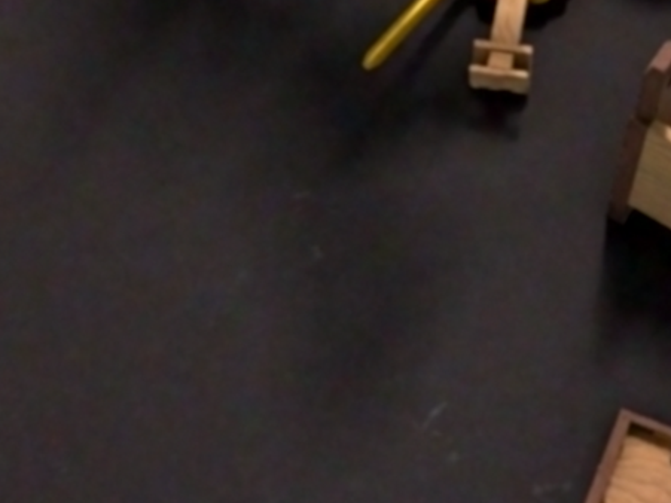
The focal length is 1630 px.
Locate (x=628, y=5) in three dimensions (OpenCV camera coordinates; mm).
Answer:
(159, -134, 871)

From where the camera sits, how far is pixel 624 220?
809 millimetres

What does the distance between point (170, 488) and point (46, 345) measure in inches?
3.73

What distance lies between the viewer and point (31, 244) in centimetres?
82.0

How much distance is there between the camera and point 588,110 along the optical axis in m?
0.843

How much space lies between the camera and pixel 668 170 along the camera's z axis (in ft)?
2.436

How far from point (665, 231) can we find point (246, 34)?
245 millimetres

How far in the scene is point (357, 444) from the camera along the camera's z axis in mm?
769

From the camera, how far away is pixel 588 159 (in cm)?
83.0

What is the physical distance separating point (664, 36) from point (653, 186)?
13.3cm

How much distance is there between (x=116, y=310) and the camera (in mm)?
803

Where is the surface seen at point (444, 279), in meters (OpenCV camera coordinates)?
(0.054, 0.014, 0.804)

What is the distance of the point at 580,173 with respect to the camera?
2.714 ft

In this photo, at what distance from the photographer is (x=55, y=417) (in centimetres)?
78.1

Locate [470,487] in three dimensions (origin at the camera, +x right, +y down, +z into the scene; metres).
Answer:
(0.063, 0.109, 0.758)
